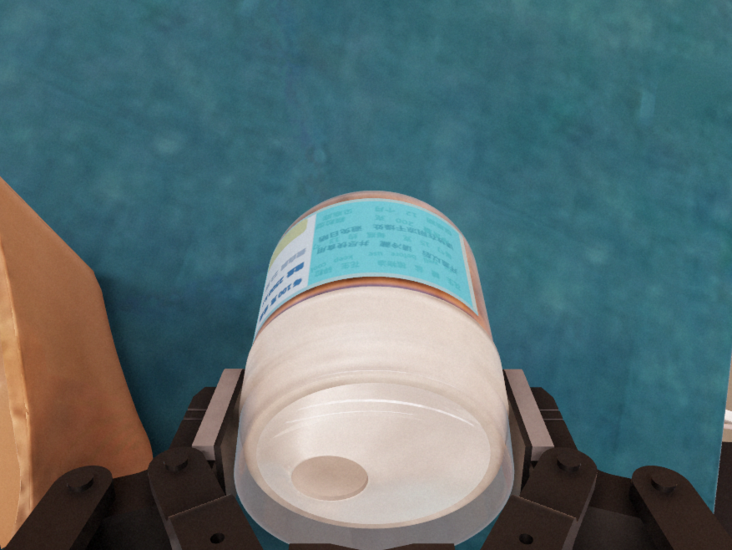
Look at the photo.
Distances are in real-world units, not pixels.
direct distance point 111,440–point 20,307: 85 millimetres
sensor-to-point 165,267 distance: 325 millimetres
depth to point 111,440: 240 millimetres
